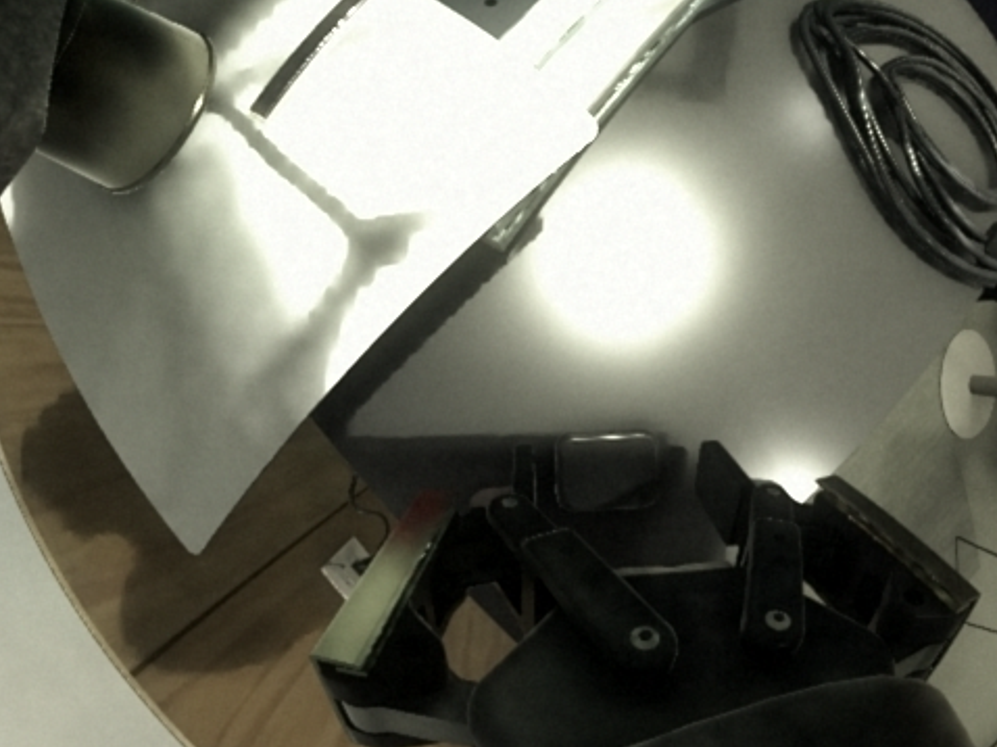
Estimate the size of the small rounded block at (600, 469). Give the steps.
True size ≈ 4.2 cm
Opposite edges: (554, 472), (658, 467)
Size in pixels = √((658 - 554)² + (472 - 467)²) = 104 px
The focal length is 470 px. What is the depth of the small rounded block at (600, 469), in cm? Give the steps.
Distance = focal length · true size / size in pixels = 470 · 4.2 / 104 = 19.0 cm
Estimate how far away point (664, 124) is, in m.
0.161
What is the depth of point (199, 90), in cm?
10.7
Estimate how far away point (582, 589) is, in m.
0.082
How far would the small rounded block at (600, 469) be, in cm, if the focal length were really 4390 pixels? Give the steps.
Distance = focal length · true size / size in pixels = 4390 · 4.2 / 104 = 177.3 cm
